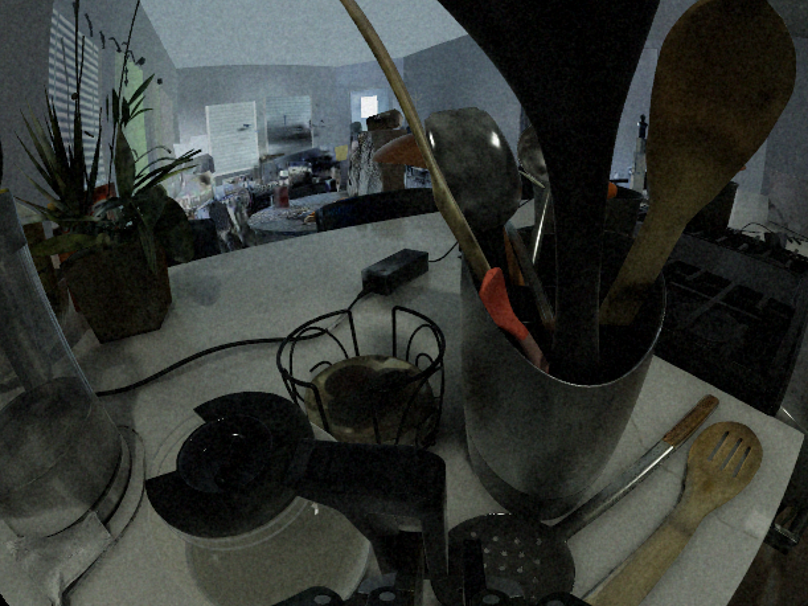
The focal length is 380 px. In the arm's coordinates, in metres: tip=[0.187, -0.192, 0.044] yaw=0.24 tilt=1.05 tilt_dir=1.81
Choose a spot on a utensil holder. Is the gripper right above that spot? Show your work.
Utensil holder: at (571, 429)
Going straight down, the gripper lands at: (448, 601)
Error right in the picture: about 0.055 m
Error up in the picture: about 0.040 m
Picture right, in the arm's axes = (cos(yaw), sin(yaw)) = (cos(0.24), sin(0.24)) = (0.971, 0.238)
Picture up, in the arm's axes = (-sin(yaw), cos(yaw)) = (-0.238, 0.971)
Move = error right * picture right + error up * picture up = 0.055 * (0.971, 0.238) + 0.040 * (-0.238, 0.971) = (0.044, 0.052) m
New position = tip + move = (0.187, -0.192) + (0.044, 0.052) = (0.231, -0.140) m
Length of the move = sqrt(0.044^2 + 0.052^2) = 0.068 m
Lined up (within 0.02 m)? 0.068 >= 0.02, so no
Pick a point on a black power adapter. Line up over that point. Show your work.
Black power adapter: at (400, 266)
Going straight down, the gripper lands at: (448, 601)
Error right in the picture: about -0.077 m
Error up in the picture: about 0.435 m
Picture right, in the arm's axes = (cos(yaw), sin(yaw)) = (cos(0.24), sin(0.24)) = (0.971, 0.238)
Picture up, in the arm's axes = (-sin(yaw), cos(yaw)) = (-0.238, 0.971)
Move = error right * picture right + error up * picture up = -0.077 * (0.971, 0.238) + 0.435 * (-0.238, 0.971) = (-0.178, 0.404) m
New position = tip + move = (0.187, -0.192) + (-0.178, 0.404) = (0.009, 0.212) m
Length of the move = sqrt((-0.178)^2 + 0.404^2) = 0.441 m
Lined up to begin with (within 0.02 m)? 0.441 >= 0.02, so no
